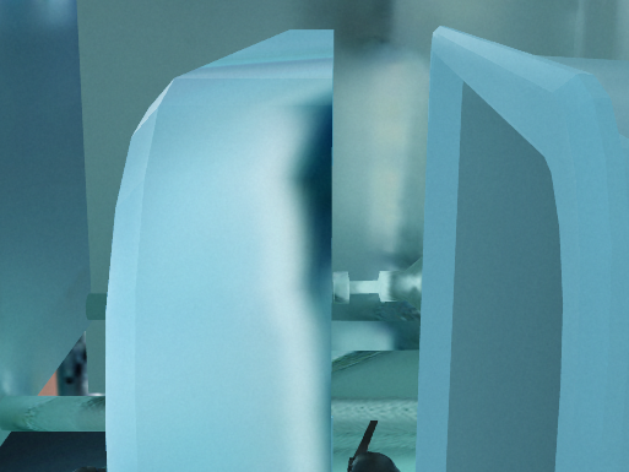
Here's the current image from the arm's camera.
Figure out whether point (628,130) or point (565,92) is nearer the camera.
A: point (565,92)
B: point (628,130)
A
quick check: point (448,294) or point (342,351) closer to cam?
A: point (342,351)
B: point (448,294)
B
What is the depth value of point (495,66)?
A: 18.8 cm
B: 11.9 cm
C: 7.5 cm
A
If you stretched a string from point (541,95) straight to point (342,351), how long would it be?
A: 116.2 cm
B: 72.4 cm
B
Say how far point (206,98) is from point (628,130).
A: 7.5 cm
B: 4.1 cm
A
